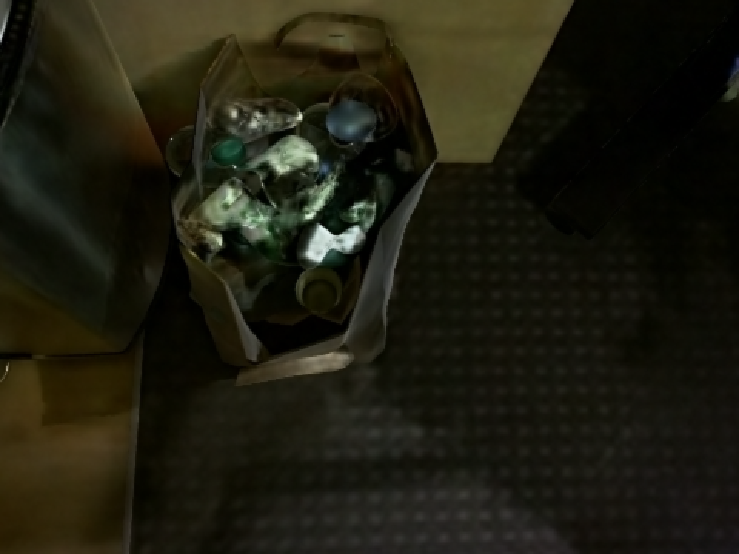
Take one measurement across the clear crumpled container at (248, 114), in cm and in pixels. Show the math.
Real size: about 9.7 cm
Edges: (206, 116), (299, 123)
Apparent size = sqrt((299 - 206)^2 + (123 - 116)^2) = 93 px
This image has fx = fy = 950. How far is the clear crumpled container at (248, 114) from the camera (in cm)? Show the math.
Depth = focal length * real size / apparent size = 950 * 9.7 / 93 = 99.1 cm
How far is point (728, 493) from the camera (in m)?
1.225
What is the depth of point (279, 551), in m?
1.142
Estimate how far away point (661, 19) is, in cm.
143.7
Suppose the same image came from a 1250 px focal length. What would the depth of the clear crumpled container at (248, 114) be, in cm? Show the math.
Depth = focal length * real size / apparent size = 1250 * 9.7 / 93 = 130.4 cm
